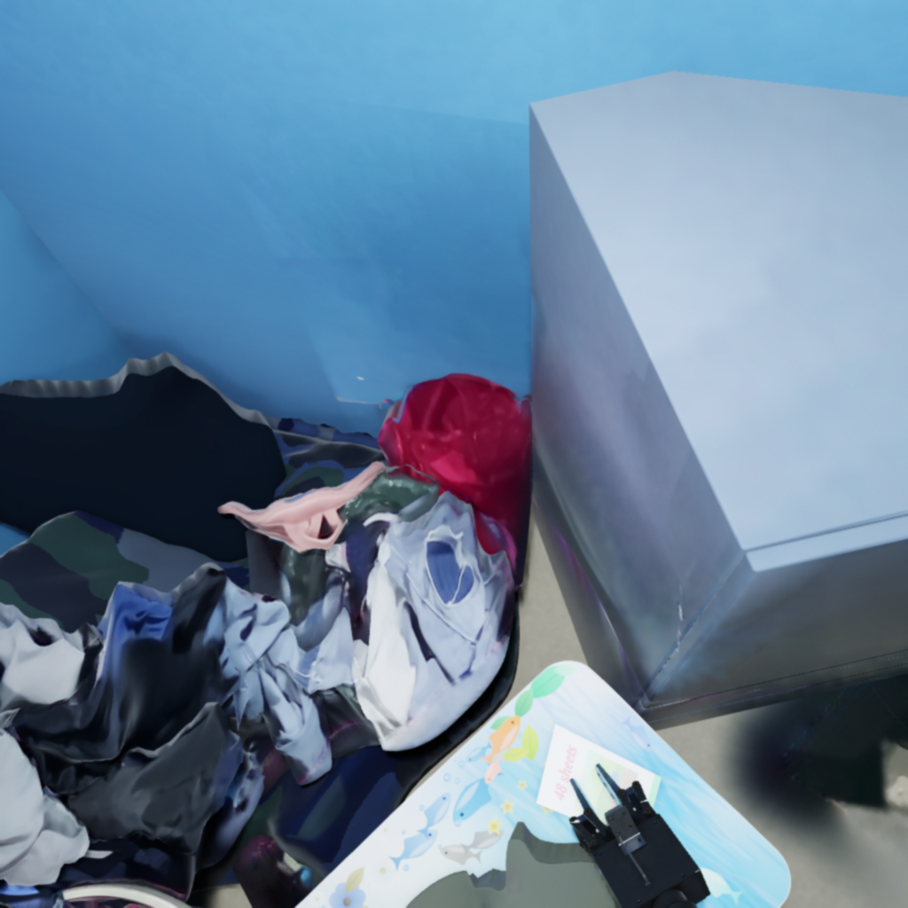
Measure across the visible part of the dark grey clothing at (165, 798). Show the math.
Real span ≈ 23.4 cm
Edge pixels: (92, 843), (242, 752)
Span in pixels = sqrt((242 - 92)^2 + (843 - 752)^2) = 175 px
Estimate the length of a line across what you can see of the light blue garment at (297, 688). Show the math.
Real span ≈ 29.6 cm
Edge pixels: (285, 603), (310, 781)
Span in pixels = sqrt((310 - 285)^2 + (781 - 603)^2) = 180 px
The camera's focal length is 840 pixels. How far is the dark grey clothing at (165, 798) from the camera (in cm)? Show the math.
Depth = focal length * real span / span in pixels = 840 * 23.4 / 175 = 112.3 cm
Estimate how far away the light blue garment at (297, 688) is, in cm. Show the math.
Depth = focal length * real span / span in pixels = 840 * 29.6 / 180 = 138.1 cm
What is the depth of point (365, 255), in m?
1.23
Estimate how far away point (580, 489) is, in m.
1.18
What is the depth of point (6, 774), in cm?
96.6
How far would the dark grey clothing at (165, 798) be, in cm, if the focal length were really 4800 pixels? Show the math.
Depth = focal length * real span / span in pixels = 4800 * 23.4 / 175 = 641.8 cm
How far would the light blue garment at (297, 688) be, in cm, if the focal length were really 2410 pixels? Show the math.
Depth = focal length * real span / span in pixels = 2410 * 29.6 / 180 = 396.3 cm
